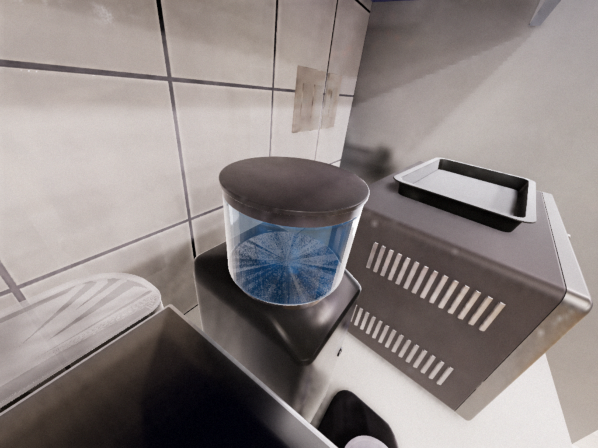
Depth to the tray @ (455, 181), please.
=> The tray @ (455, 181) sits 50.9 cm from the camera.
Along the viewing direction, how far away is point (395, 269)?
=> The scene depth at point (395, 269) is 33.8 cm.
How far into the scene is point (385, 345), counting from the camera?
=> From where the picture was taken, point (385, 345) is about 39.7 cm away.
am i right that point (42, 77) is further from camera than point (513, 299)
Reply YES or NO.
=> NO
Point (155, 112) — depth?
=> From the lens, point (155, 112) is about 29.2 cm away.
What's the camera depth reading for point (200, 347)?
=> In this image, the depth of point (200, 347) is roughly 11.6 cm.
Is point (415, 21) nearer than 100 cm to the camera or not? Reply YES or NO.
=> YES
Taking depth into account, what's the distance between point (155, 112) and the tray @ (455, 181)?
=> In the real scene, point (155, 112) and the tray @ (455, 181) are separated by 56.1 cm, point to point.
